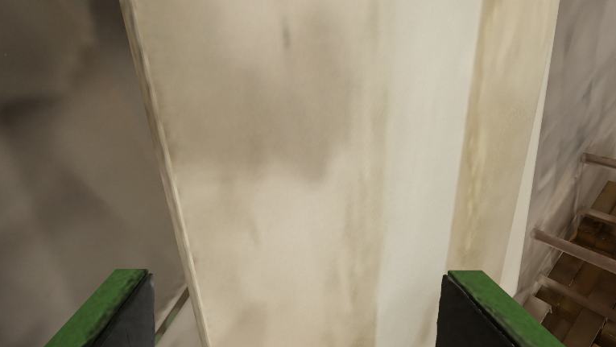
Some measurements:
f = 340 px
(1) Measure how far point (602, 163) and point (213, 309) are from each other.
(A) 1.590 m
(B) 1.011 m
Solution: A
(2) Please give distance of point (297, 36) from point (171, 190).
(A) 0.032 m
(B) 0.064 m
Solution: B
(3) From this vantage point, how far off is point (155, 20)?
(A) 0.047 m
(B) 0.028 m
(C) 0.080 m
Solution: C
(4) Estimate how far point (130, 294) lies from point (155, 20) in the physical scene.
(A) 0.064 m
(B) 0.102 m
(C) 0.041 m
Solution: A
